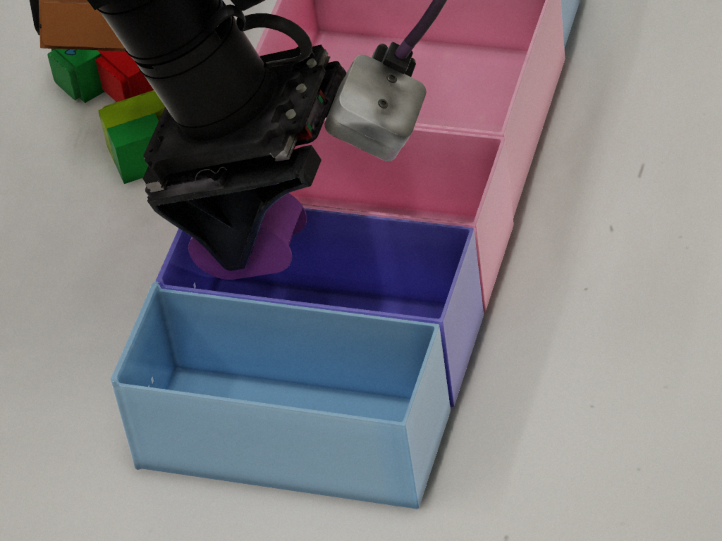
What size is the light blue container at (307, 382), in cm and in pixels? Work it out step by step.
Physical size ~ 18.7 cm
Opposite edges: (113, 370), (447, 420)
Apparent size = sqrt((447 - 113)**2 + (420 - 370)**2) = 338 px
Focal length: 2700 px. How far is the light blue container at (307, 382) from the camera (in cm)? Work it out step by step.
Distance from the camera = focal length * physical size / apparent size = 2700 * 18.7 / 338 = 149.4 cm
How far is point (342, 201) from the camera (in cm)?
164.7
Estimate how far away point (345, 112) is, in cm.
138.8
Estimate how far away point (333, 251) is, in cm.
156.8
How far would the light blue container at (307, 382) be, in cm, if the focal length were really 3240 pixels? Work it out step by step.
Distance from the camera = focal length * physical size / apparent size = 3240 * 18.7 / 338 = 179.3 cm
